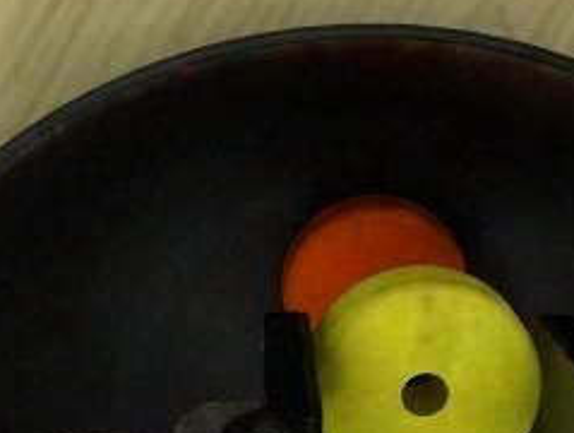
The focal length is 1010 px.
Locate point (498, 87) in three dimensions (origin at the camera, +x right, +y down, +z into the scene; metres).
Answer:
(0.037, -0.023, 0.177)

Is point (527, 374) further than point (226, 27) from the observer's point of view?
No

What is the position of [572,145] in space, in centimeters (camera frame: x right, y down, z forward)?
(5.2, -1.3, 18.6)

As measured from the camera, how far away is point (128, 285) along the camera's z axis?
0.211 metres

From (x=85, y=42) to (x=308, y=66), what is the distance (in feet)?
0.160

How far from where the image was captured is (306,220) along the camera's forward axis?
0.209 metres

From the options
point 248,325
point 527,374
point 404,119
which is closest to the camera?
point 527,374

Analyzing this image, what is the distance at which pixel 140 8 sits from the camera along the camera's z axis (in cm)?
19.7

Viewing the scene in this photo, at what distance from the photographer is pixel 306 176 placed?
20.6 cm

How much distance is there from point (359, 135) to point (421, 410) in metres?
0.060

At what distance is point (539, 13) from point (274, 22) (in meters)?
0.053

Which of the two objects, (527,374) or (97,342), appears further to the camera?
(97,342)

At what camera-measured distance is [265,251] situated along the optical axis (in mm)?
211

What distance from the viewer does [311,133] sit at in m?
0.199

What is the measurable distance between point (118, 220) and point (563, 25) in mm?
97

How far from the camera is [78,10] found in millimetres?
196

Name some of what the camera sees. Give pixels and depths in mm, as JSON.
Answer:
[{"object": "yellow disc", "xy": [371, 388], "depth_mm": 160}]

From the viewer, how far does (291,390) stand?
13.8 centimetres
